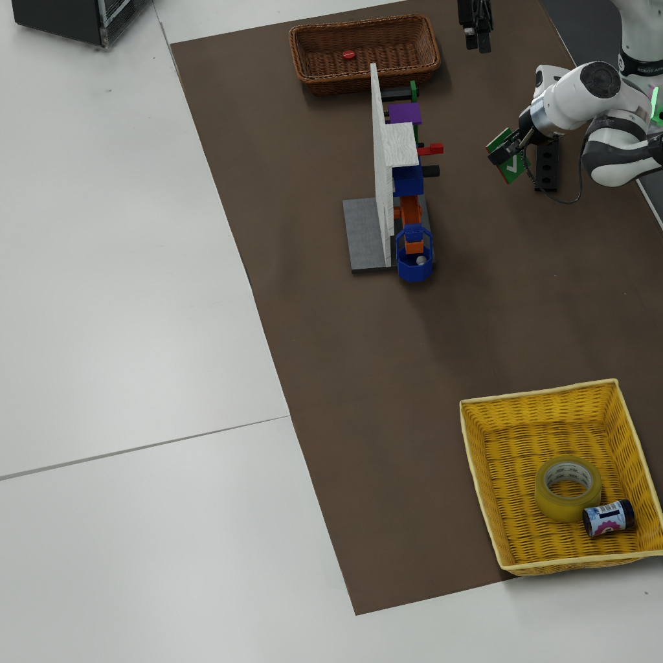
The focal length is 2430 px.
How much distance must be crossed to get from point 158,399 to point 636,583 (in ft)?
3.075

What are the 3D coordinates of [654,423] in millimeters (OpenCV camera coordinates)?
(568, 161, 4277)

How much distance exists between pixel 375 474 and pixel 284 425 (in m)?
0.203

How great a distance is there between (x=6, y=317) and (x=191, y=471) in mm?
541

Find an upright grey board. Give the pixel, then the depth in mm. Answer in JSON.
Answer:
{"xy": [369, 252], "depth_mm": 4617}

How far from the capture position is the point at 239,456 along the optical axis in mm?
4278

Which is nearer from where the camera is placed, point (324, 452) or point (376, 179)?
point (324, 452)

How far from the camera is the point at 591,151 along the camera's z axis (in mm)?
4154

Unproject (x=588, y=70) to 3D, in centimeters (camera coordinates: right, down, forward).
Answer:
(43.7, -44.2, 413.0)

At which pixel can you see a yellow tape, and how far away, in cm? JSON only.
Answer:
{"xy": [570, 510], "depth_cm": 409.5}

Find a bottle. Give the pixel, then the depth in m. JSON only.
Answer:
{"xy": [614, 512], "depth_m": 4.073}

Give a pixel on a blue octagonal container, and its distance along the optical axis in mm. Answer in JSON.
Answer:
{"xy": [407, 272], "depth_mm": 4500}

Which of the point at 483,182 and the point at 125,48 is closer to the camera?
the point at 483,182

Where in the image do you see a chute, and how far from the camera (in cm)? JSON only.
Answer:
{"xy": [411, 211], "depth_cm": 452.5}

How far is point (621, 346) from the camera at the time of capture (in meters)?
4.412

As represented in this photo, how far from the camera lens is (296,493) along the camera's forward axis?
421.2 cm

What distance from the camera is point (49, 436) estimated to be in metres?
4.331

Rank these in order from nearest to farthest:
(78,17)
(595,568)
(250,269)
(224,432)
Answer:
(595,568) < (224,432) < (250,269) < (78,17)

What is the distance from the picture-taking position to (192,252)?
4.665m

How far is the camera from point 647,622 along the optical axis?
397.4 cm

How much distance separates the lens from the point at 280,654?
156.33 inches

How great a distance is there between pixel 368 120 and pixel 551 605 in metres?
1.301
